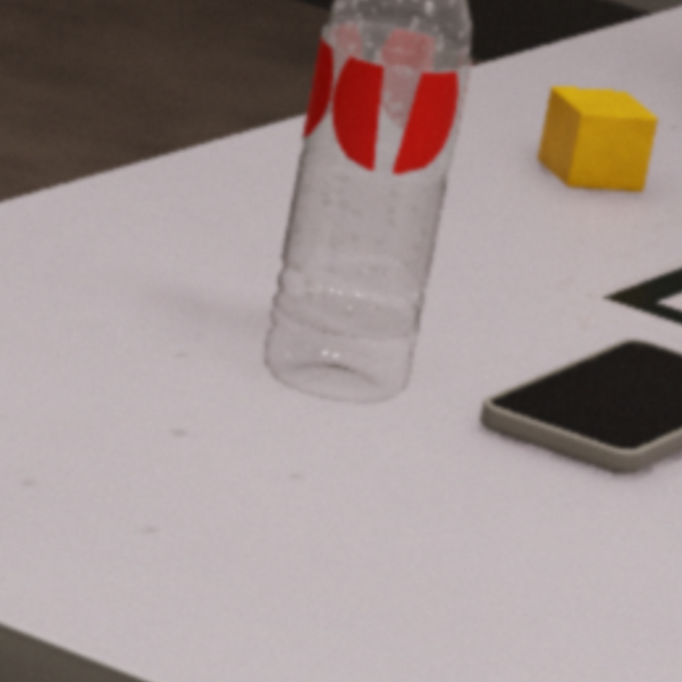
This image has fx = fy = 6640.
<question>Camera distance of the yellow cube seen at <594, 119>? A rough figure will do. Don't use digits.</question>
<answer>Three hundred nineteen centimetres</answer>
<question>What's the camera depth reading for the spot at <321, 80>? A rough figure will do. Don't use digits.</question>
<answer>Two hundred eighty centimetres</answer>
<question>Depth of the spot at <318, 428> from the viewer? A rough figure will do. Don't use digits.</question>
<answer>Two hundred seventy-nine centimetres</answer>
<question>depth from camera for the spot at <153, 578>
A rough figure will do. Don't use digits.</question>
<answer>Two hundred fifty-eight centimetres</answer>
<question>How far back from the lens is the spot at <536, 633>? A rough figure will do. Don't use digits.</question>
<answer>Two hundred sixty centimetres</answer>
